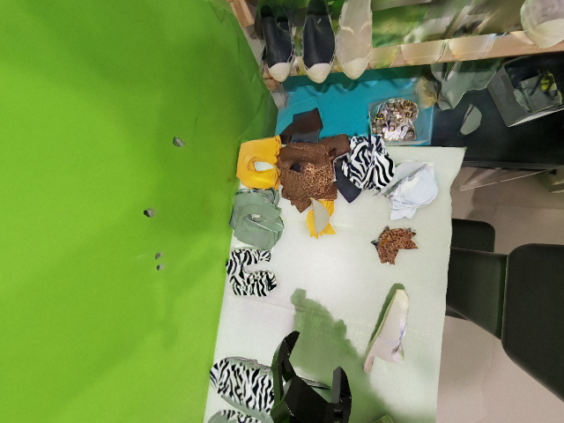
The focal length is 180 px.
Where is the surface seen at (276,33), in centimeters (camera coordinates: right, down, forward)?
(-1.5, -45.2, 45.8)

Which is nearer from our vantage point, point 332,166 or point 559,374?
point 559,374

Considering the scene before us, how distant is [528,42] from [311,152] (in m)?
0.475

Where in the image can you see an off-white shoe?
(395, 330)

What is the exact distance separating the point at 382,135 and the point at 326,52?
0.324m

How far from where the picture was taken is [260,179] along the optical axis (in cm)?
57.9

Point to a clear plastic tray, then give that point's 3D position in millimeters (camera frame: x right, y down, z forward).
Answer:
(420, 129), at (463, -272, 601)

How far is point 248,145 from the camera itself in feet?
1.918

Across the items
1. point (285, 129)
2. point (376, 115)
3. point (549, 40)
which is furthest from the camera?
point (285, 129)

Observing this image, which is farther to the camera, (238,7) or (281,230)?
(281,230)

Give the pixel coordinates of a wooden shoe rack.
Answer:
[466,52]

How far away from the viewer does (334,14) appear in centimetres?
50.0

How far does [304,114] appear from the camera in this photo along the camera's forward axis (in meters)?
0.730

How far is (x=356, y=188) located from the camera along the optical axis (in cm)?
52.5

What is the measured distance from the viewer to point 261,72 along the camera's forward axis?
0.521 metres

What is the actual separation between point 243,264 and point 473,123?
2.801ft

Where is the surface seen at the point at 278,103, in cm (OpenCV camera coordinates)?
(-1.3, -44.4, 74.2)

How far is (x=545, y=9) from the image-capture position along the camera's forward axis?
0.342 metres

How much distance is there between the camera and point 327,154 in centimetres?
52.3

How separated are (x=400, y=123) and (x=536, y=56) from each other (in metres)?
0.348
